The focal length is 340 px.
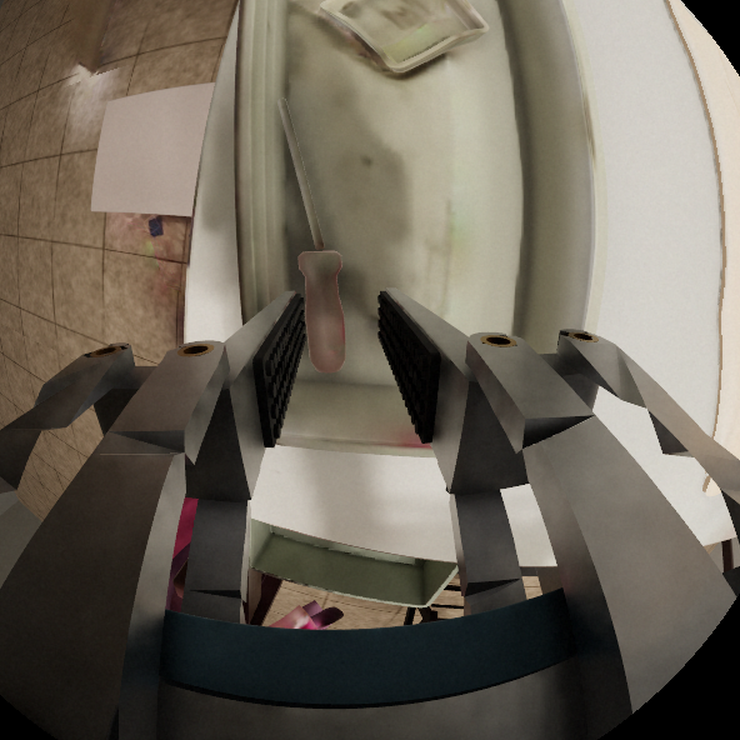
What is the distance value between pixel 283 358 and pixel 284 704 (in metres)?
0.071

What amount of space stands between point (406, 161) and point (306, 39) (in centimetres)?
8.3

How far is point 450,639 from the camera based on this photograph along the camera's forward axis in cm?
1.5

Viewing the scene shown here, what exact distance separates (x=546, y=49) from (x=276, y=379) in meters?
0.163

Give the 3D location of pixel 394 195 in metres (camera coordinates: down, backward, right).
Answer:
(-0.075, -0.131, 0.012)

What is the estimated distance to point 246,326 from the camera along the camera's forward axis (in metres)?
0.076

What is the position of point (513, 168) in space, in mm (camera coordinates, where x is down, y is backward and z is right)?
(-87, -121, 67)

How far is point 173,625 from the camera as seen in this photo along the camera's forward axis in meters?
0.014

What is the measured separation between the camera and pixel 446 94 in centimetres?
11.0

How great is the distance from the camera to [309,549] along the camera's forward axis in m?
0.354

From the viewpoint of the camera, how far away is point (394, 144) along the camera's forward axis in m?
0.122

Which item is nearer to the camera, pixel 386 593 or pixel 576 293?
pixel 576 293

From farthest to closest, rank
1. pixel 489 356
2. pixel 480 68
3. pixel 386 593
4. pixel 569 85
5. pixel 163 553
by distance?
pixel 386 593, pixel 480 68, pixel 569 85, pixel 489 356, pixel 163 553

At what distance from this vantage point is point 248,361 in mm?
56

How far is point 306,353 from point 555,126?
6.09 inches

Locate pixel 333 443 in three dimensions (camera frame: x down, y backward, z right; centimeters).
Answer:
(2.9, -13.1, -1.4)

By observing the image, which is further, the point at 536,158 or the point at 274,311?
the point at 536,158

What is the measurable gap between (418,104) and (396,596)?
42.4 centimetres

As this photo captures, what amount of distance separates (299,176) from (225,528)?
12.9 centimetres

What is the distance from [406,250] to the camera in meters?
0.140

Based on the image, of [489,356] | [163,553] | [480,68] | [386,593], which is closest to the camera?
[163,553]

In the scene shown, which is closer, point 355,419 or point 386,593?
point 355,419

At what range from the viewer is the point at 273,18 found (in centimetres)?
8.2
